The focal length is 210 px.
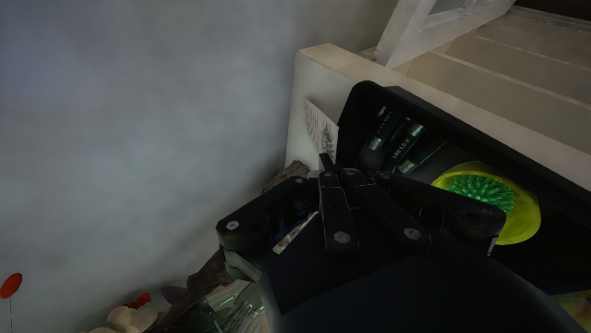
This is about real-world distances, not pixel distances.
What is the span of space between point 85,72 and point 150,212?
0.504ft

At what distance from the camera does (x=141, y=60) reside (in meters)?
0.148

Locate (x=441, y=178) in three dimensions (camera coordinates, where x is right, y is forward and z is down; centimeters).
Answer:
(10.6, 15.0, 0.8)

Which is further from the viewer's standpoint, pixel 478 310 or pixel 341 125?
pixel 341 125

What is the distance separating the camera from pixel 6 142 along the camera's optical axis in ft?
0.412

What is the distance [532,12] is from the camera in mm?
727

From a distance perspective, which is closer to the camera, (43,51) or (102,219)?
(43,51)

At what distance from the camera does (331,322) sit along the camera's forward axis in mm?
40

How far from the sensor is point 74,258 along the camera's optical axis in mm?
201

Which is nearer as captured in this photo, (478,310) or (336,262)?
(478,310)

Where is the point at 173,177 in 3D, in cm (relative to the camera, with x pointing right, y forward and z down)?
(-13.4, 22.6, 1.2)

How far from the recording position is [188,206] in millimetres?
272

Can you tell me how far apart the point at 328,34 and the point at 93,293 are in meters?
0.425

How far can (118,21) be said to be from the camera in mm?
129

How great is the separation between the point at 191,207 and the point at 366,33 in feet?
1.186

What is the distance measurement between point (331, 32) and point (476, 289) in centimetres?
30.0

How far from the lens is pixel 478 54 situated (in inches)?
24.17
